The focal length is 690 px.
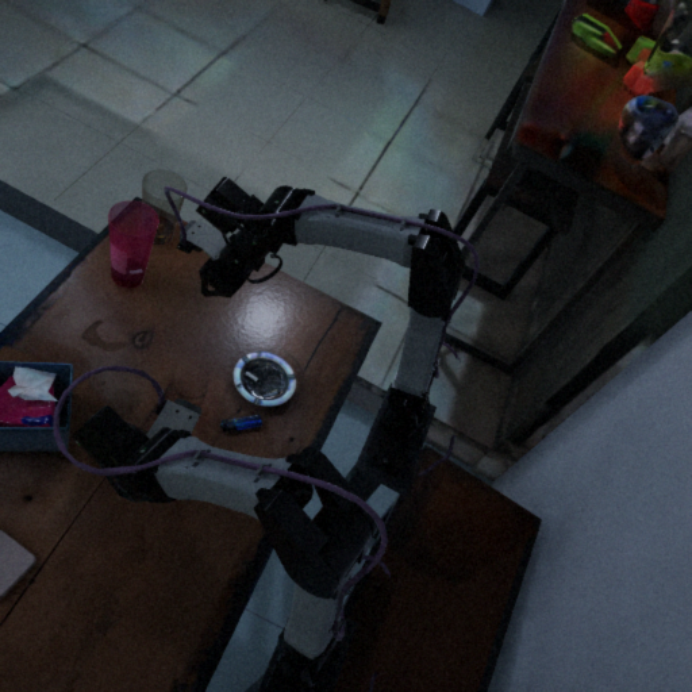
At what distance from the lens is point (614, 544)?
1.347 m

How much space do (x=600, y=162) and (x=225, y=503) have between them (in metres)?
1.429

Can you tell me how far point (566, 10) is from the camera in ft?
7.408

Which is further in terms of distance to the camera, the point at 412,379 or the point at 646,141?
the point at 646,141

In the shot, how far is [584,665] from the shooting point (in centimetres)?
123.5

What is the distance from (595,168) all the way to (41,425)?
1.412m

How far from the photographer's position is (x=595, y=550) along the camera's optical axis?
4.601ft

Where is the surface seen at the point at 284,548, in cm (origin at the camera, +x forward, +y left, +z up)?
(69.3, 6.1, -20.2)

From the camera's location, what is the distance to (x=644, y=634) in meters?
1.120

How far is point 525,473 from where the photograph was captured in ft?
6.577

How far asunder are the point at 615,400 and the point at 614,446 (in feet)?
0.512

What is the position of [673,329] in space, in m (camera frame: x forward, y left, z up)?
(1.569, -0.741, 0.038)

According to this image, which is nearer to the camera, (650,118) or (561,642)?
(561,642)

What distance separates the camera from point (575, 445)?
1.766 meters

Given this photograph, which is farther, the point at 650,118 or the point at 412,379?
the point at 650,118

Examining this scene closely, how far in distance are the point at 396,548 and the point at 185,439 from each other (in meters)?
0.835

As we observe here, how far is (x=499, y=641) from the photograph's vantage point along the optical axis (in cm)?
147.5
